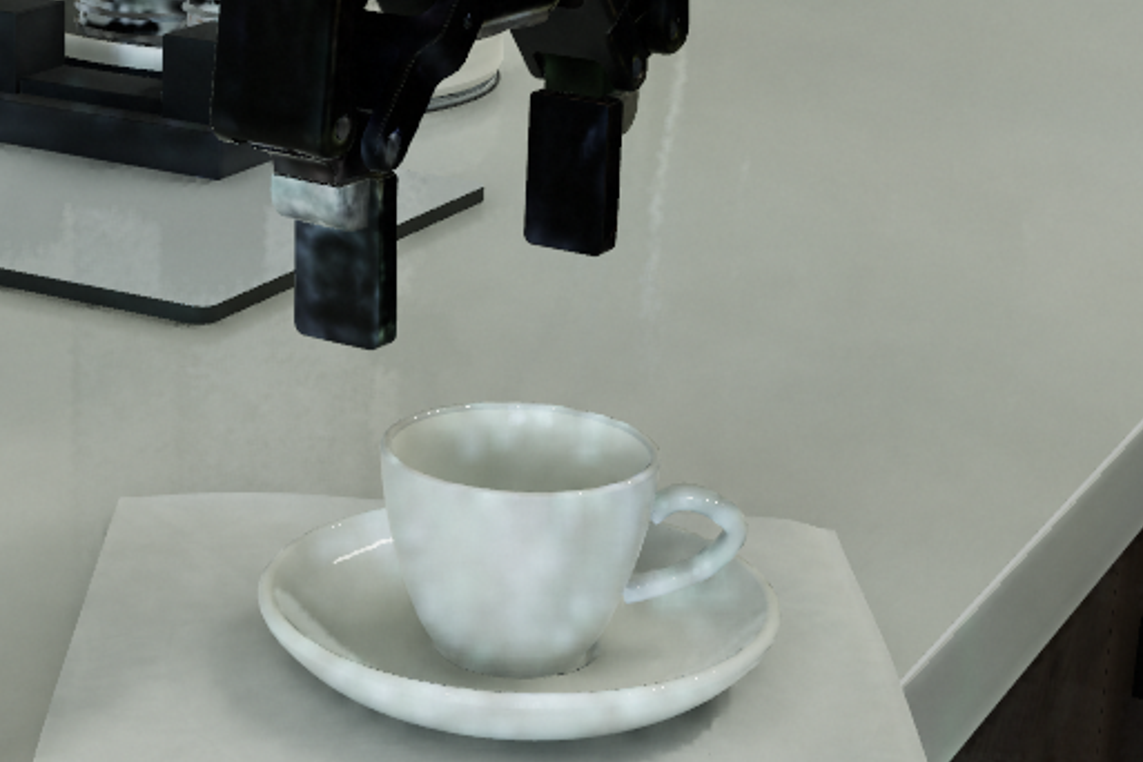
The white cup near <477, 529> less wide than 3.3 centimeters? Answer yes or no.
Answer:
No.
